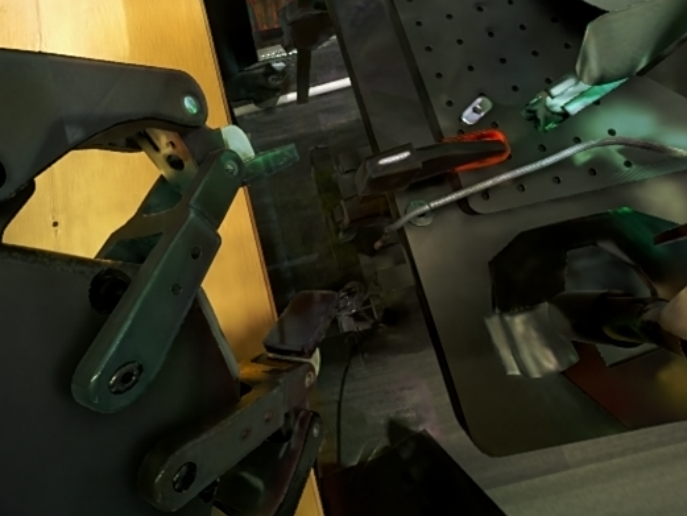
1. Say whether the spot at pixel (358, 267) sits closer to the lens than the spot at pixel (477, 95) does. (Y/N)
N
2. Which one is more distant from the lens: the spot at pixel (376, 316) or the spot at pixel (140, 98)?
The spot at pixel (376, 316)
3. Could you estimate how far the spot at pixel (543, 301) is from the camera?
0.240 m
